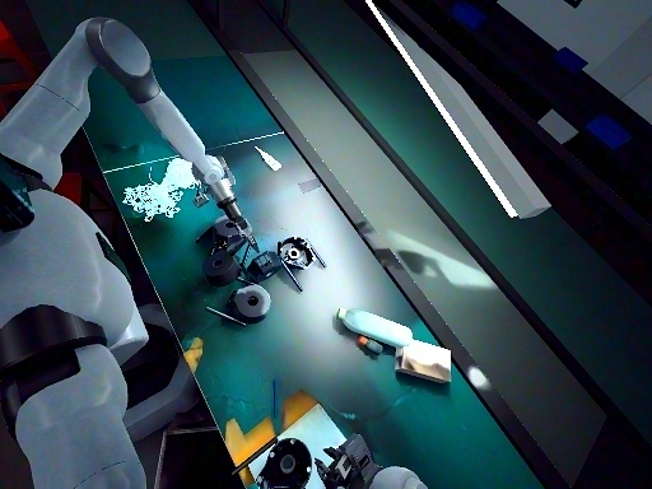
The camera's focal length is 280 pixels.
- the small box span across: 0.118 metres
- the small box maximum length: 0.198 metres
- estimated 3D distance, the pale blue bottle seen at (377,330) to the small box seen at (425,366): 0.212 metres
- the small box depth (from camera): 0.998 metres
